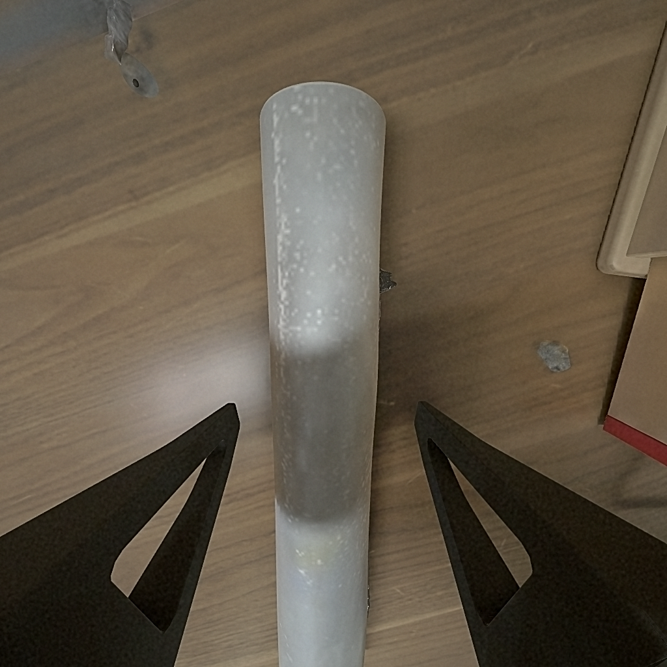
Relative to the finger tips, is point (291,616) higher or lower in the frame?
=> lower
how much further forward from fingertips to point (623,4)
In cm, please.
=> approx. 7.5 centimetres
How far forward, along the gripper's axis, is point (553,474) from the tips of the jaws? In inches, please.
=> approx. 0.3 inches
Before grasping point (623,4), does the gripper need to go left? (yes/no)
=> no
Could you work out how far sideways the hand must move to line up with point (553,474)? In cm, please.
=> right: 13.3 centimetres
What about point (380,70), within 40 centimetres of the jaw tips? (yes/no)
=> yes
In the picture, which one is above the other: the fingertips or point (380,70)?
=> point (380,70)
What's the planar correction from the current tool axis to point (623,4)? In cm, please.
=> right: 12.6 centimetres / up: 15.6 centimetres
